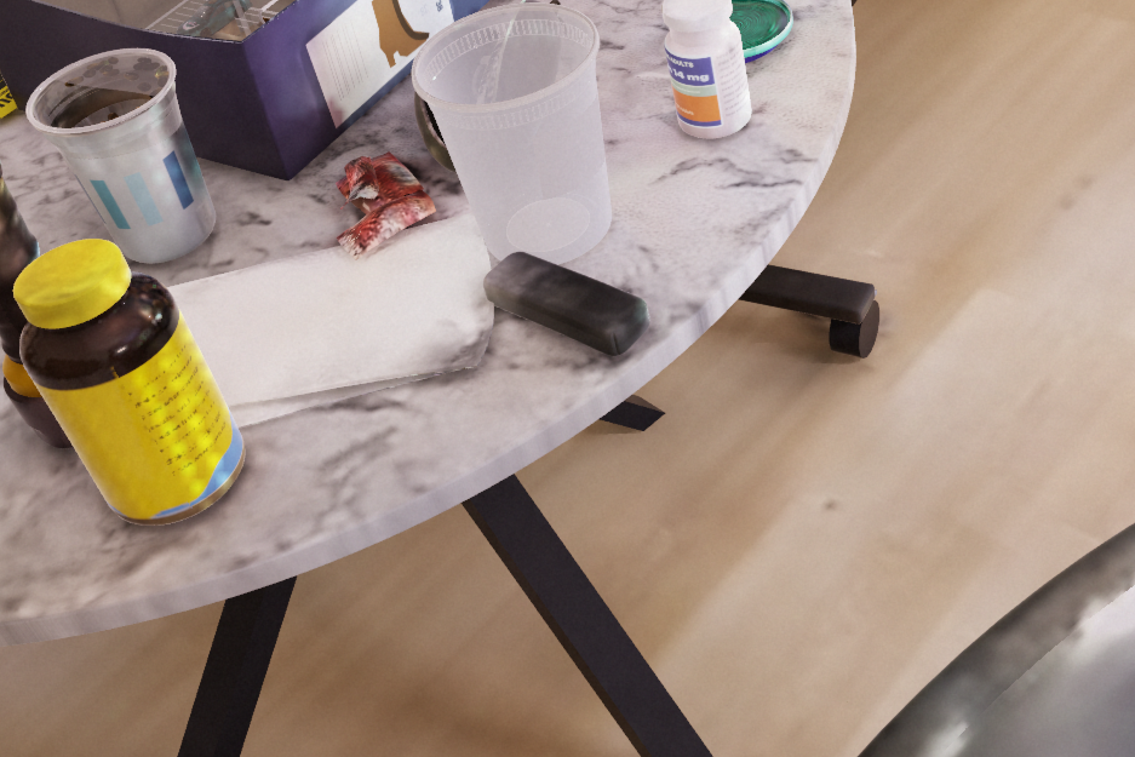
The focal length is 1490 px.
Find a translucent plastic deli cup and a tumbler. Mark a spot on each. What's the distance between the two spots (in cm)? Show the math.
Translucent plastic deli cup: pixel (500, 72), depth ≈ 97.7 cm
Tumbler: pixel (148, 187), depth ≈ 99.5 cm
Offset in the image plane ≈ 24.8 cm
Depth offset = 99.5 − 97.7 = 1.8 cm
Distance = √(offset in the image plane² + depth offset²) = √(24.8² + 1.8²) = 24.9 cm
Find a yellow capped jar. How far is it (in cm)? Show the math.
Position in the image: (153, 399)
Edges: (69, 439), (209, 367)
Size in pixels = √((209 − 69)² + (439 − 367)²) = 157 px
True size ≈ 8.2 cm
Distance from the camera = focal length × true size / size in pixels = 1490 × 8.2 / 157 = 77.8 cm
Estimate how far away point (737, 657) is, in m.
1.604
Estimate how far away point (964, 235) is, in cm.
206.8
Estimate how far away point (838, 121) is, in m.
1.043
